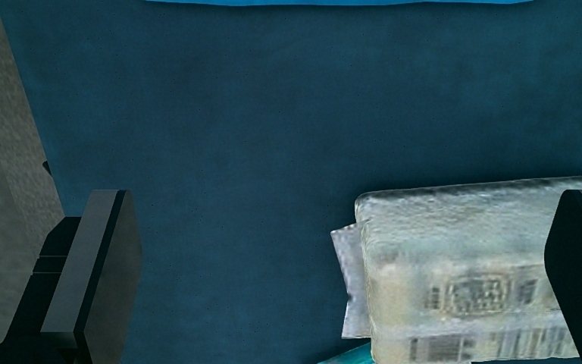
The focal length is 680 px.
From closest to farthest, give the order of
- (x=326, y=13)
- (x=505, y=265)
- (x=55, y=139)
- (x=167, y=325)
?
(x=326, y=13), (x=505, y=265), (x=55, y=139), (x=167, y=325)

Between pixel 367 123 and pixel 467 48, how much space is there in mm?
75

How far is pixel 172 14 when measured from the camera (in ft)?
1.229

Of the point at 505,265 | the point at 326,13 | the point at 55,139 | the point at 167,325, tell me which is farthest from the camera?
the point at 167,325

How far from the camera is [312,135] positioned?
427 mm

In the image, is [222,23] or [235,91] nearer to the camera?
[222,23]

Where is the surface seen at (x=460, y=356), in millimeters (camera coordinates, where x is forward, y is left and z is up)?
(455, -113, -117)

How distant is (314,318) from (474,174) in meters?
0.180

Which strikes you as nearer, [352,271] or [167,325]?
[352,271]

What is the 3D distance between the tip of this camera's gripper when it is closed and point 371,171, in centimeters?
30.4

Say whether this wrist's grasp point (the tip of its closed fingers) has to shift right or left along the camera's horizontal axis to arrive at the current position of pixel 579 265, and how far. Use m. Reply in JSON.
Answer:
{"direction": "right", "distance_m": 0.043}

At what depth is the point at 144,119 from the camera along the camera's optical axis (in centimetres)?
41.9

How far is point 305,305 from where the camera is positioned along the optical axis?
1.744 ft

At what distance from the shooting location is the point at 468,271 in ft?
1.328

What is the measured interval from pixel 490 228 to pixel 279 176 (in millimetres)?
137

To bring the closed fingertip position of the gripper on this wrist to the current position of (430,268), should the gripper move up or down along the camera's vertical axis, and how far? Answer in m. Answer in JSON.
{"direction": "down", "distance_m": 0.047}

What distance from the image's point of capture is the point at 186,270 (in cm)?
50.6

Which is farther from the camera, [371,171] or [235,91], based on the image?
[371,171]

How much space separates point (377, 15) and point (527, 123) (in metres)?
0.122

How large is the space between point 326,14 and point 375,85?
0.055m

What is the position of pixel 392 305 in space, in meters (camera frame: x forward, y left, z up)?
(0.424, -0.063, -0.077)

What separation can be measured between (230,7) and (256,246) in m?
0.185

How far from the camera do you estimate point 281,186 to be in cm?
45.4

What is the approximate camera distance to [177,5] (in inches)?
14.61

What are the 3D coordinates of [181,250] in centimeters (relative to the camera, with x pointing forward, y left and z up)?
(49.3, 7.9, -5.0)

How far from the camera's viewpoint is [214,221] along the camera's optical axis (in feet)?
1.557

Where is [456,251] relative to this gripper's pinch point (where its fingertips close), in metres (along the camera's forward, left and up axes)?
(0.254, -0.086, -0.036)
